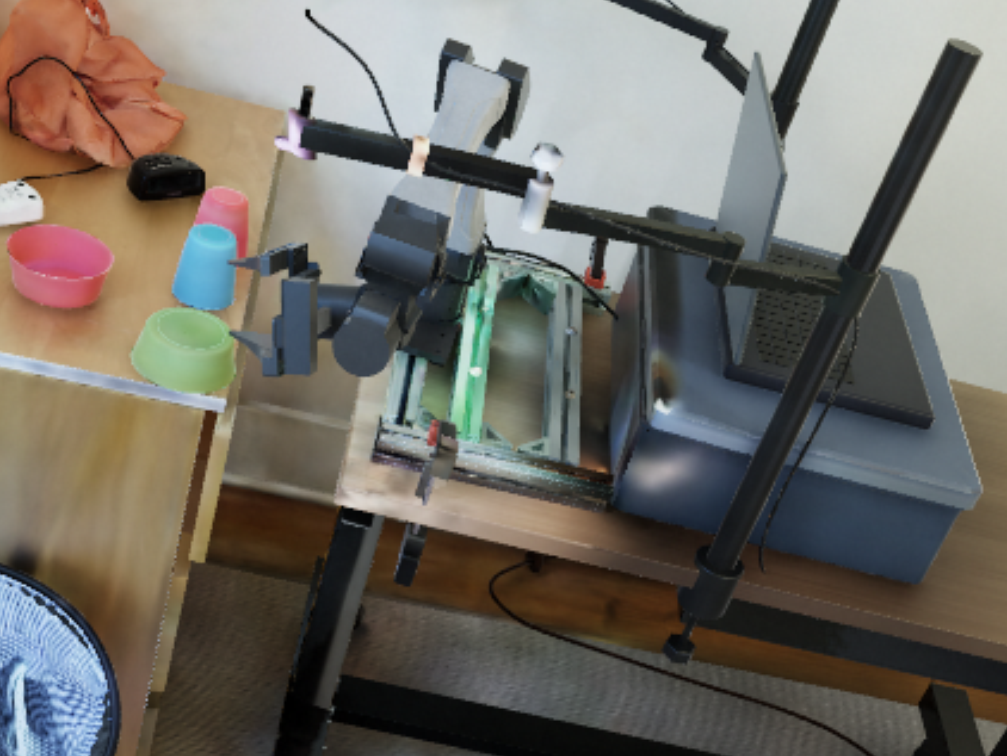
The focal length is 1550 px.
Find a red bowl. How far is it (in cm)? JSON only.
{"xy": [75, 280], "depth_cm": 175.3}
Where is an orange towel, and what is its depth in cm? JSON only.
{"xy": [72, 36], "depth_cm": 206.6}
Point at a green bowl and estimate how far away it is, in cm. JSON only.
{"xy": [204, 339], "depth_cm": 173.1}
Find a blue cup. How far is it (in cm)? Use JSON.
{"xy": [213, 246], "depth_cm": 182.5}
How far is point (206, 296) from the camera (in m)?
1.856
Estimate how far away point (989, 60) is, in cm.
240.9
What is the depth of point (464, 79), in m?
1.570
